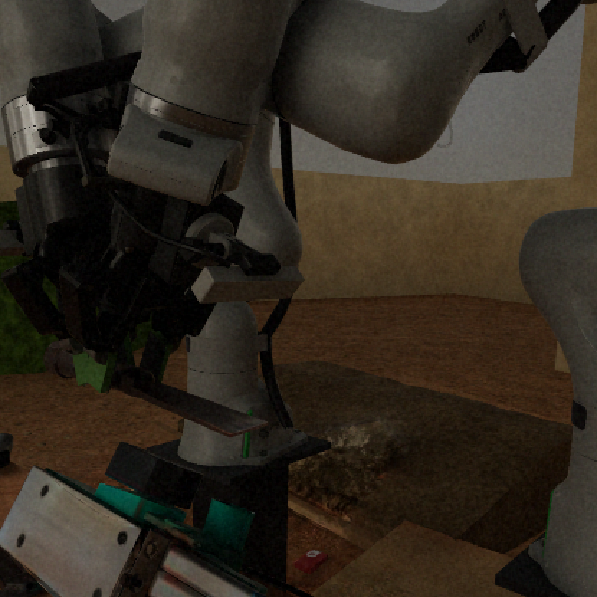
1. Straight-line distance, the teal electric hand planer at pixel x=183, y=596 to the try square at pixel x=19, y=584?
Approx. 27.0 centimetres.
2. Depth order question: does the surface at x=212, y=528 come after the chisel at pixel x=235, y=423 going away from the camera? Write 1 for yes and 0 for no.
1
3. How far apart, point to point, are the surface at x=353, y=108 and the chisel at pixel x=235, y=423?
Approx. 22.5 centimetres.
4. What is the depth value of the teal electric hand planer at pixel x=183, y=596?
Approx. 47.4 centimetres.
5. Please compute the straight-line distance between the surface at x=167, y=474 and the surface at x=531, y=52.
Approx. 43.7 centimetres.
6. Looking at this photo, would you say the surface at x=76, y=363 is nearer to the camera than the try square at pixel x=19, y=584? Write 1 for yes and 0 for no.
1
